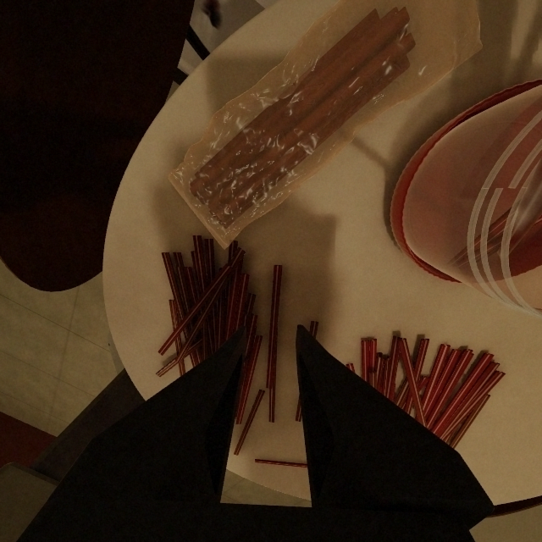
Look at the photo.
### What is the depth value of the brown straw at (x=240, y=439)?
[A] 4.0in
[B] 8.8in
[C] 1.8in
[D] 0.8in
[B]

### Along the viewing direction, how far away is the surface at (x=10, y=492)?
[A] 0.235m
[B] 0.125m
[A]

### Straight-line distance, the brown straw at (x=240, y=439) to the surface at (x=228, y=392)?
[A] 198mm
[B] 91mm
[A]

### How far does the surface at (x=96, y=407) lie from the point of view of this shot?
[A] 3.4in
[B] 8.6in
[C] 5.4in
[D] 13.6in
[D]

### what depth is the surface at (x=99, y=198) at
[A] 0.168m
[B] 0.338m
[B]

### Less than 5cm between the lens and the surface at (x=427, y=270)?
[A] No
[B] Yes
[A]

